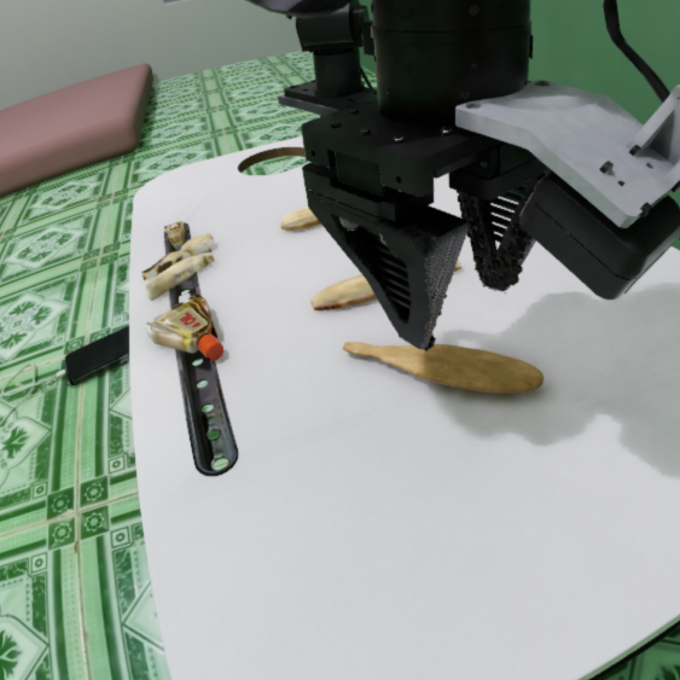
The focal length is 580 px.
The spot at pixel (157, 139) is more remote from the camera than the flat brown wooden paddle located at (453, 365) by 133.1 cm.
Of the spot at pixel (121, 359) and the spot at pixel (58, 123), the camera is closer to the spot at pixel (121, 359).
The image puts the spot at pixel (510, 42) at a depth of 17.0 cm.
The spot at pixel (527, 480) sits 23.5 cm from the camera.
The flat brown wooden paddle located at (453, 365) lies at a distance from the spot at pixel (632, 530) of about 12.1 cm.
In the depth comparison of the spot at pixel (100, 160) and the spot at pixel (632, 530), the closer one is the spot at pixel (632, 530).
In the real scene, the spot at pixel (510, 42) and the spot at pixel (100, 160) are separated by 159.3 cm, point to point.
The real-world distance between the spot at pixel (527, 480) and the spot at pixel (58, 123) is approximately 184.3 cm.
